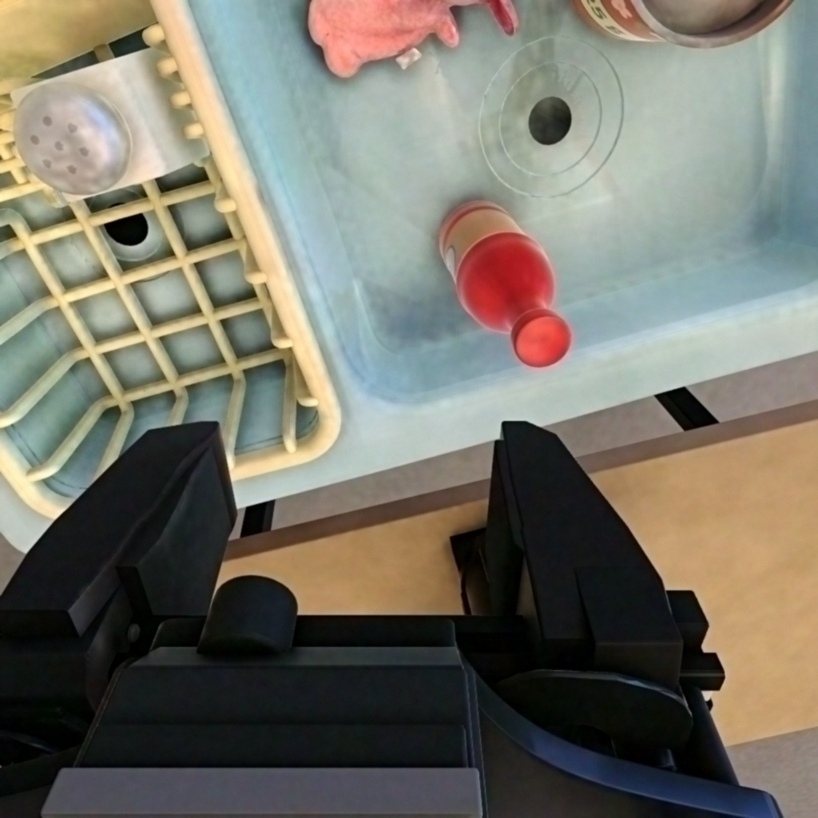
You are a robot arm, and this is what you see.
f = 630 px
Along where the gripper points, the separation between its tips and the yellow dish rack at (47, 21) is 0.117 meters.
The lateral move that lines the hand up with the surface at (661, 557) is 0.199 meters to the right.
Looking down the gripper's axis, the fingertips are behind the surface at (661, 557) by 0.235 meters.
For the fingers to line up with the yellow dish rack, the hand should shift 0.095 meters to the left.
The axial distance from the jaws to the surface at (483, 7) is 0.177 meters.
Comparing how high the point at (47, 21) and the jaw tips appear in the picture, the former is higher.
